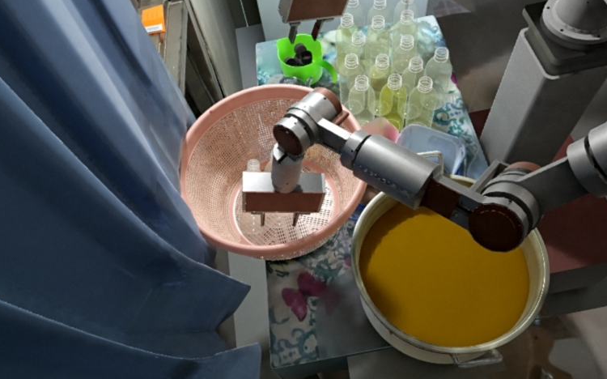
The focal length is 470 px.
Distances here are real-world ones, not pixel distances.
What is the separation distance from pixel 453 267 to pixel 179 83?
68.3 centimetres

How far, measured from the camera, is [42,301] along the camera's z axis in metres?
0.435

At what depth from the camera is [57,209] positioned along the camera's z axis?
0.420 m

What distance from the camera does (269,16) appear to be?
1.535m

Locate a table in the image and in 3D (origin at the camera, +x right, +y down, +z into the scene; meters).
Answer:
(311, 377), at (0.023, 0.514, 1.273)

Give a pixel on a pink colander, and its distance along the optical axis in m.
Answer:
[324,236], 0.853 m

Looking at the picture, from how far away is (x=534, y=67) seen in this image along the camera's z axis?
3.047ft

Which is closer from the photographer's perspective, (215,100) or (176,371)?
(176,371)

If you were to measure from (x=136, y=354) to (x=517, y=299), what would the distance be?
676mm

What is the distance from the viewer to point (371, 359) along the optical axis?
36.49 inches

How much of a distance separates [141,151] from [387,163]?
1.082 ft

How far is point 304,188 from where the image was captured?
2.793 ft

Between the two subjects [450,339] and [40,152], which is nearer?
[40,152]

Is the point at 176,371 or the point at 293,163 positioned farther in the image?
the point at 293,163

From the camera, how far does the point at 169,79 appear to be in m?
0.911

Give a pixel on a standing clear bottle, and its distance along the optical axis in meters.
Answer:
(427, 101), 1.052 meters

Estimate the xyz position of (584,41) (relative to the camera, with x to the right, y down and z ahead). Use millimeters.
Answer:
(500, -263, 832)

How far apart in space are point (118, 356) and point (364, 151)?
414mm

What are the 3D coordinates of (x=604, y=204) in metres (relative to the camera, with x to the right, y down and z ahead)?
(0.875, 0.044, 1.359)

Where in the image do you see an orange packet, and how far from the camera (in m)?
[151, 25], 1.050 m

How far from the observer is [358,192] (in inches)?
34.44
